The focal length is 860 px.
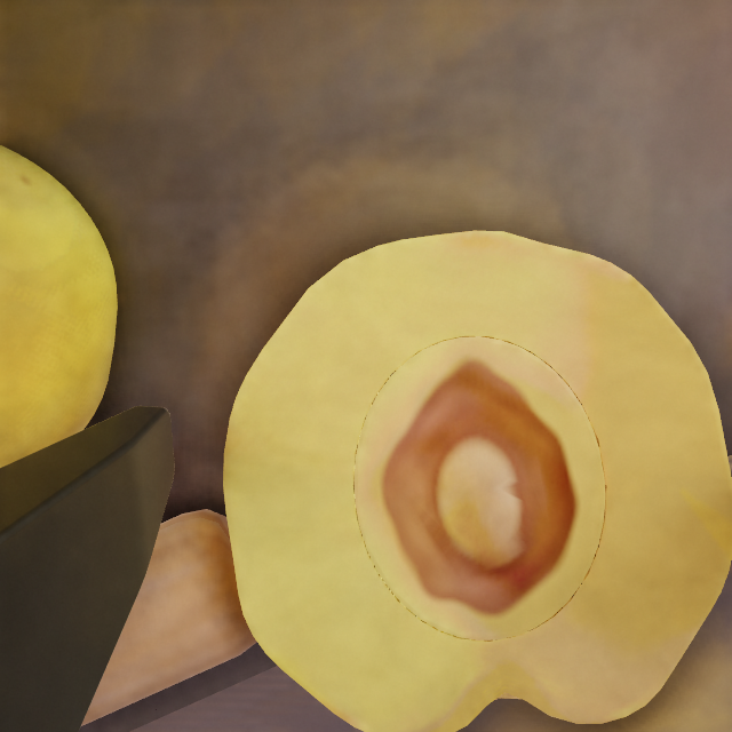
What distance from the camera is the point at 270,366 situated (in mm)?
109

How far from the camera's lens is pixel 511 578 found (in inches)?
4.34

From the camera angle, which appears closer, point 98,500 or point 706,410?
point 98,500

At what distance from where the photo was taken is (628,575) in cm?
11.0

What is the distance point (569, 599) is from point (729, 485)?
0.025 metres

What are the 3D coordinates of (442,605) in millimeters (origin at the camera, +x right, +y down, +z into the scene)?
(10, 31, 110)

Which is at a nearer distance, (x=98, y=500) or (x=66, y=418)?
(x=98, y=500)

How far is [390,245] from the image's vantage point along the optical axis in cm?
10.9

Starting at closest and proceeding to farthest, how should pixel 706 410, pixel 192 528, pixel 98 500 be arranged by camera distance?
pixel 98 500
pixel 706 410
pixel 192 528

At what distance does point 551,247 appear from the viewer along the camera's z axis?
110 mm

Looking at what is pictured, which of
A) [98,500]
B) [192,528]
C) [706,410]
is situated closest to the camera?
[98,500]

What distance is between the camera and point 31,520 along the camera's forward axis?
0.075 meters

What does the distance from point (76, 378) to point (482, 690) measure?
0.230 feet

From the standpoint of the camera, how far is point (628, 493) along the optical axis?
109mm

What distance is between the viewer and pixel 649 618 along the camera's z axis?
0.361 feet

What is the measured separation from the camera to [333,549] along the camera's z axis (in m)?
0.110

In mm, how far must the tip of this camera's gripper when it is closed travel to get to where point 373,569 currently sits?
19

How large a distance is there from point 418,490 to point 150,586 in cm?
4.4

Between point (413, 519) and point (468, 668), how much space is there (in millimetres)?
21

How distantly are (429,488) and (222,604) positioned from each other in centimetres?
3.7

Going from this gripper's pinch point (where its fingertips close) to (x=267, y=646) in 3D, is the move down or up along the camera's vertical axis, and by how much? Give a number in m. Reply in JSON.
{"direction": "down", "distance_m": 0.023}

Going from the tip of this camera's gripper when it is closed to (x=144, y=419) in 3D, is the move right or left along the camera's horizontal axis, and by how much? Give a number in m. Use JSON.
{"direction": "left", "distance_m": 0.041}

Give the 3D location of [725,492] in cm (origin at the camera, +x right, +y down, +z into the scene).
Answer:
(4.5, 1.6, 10.8)

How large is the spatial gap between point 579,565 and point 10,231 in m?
0.085

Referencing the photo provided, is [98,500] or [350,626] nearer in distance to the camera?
[98,500]

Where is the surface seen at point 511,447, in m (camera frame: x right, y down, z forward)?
(0.019, 0.010, 0.110)

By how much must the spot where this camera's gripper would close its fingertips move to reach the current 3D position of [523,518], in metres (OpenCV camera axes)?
(0.006, 0.007, 0.000)
